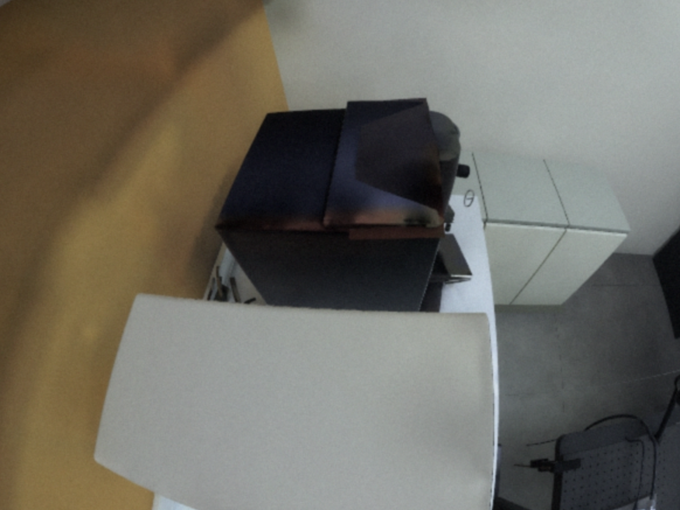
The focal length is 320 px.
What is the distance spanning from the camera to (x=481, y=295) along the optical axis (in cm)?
64.0

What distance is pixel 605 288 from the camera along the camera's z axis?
4.698 ft

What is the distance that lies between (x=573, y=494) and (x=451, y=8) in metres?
1.342

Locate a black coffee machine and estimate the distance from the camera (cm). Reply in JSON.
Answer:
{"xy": [300, 242], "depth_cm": 40.5}

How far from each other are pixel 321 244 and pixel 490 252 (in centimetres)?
93.5

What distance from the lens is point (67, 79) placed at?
25.2 cm

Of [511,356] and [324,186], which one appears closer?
[324,186]

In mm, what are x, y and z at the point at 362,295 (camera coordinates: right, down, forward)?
(38, 67, 521)

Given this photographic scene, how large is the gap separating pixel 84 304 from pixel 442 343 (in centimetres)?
43.7

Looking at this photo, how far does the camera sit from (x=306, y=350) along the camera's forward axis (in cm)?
22.9

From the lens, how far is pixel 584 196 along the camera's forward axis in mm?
982

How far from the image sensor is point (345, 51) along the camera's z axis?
900 millimetres

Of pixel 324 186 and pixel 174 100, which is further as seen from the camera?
pixel 174 100

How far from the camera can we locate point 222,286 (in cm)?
65.6

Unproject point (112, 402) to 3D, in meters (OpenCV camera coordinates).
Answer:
(-0.203, 0.134, 0.214)

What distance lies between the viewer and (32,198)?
24.0 cm

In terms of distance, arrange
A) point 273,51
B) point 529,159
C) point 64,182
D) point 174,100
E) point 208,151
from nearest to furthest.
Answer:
point 64,182, point 174,100, point 208,151, point 273,51, point 529,159

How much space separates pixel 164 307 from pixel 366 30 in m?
0.975
